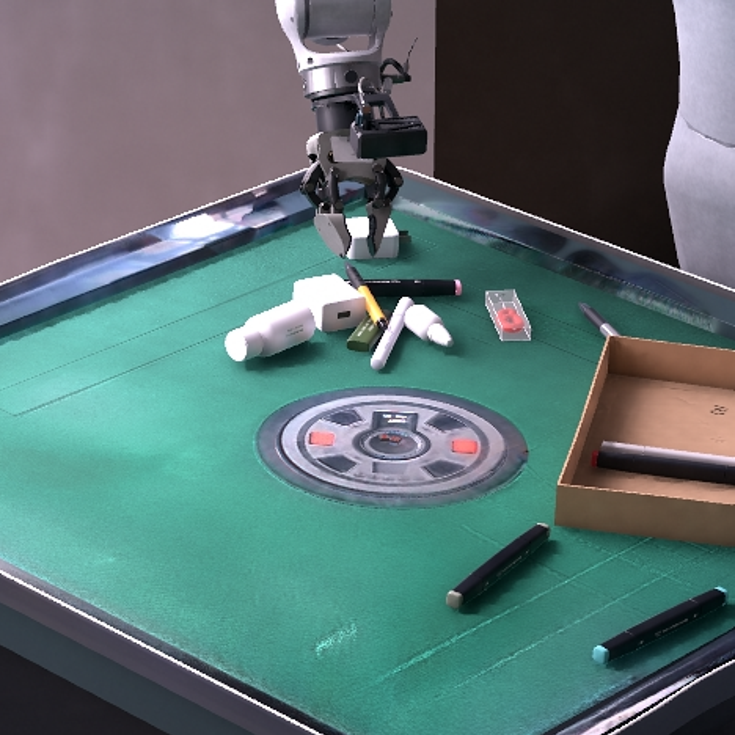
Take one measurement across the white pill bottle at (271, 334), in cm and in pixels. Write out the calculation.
Actual span ≈ 3.8 cm
Endpoints: (262, 313), (278, 351)
Span in the image = √((278 − 262)² + (351 − 313)²) = 41 px
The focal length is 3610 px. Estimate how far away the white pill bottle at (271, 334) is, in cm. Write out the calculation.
Depth = focal length × actual span / span in the image = 3610 × 3.8 / 41 = 334.6 cm
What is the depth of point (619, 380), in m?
3.339
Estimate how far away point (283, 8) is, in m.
3.479
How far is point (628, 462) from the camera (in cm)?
315.9
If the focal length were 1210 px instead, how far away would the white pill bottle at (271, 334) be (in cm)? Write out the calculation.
Depth = focal length × actual span / span in the image = 1210 × 3.8 / 41 = 112.1 cm
